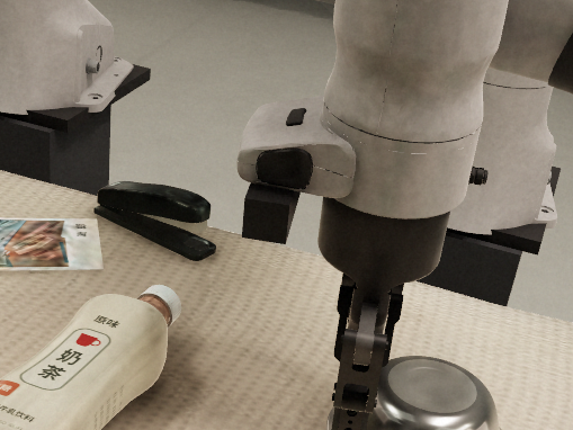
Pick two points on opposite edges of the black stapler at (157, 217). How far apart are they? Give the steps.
Real size ≈ 5.1 cm
Edges: (148, 239), (173, 186)
Size in the image = √((173 − 148)² + (239 − 186)²) = 59 px
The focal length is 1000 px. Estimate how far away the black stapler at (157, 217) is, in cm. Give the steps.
Depth = focal length × real size / size in the image = 1000 × 5.1 / 59 = 86.4 cm
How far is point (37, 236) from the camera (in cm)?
85.1
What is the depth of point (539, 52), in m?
0.55
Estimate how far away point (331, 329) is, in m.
0.80
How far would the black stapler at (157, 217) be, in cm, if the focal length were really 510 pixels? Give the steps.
Depth = focal length × real size / size in the image = 510 × 5.1 / 59 = 44.1 cm
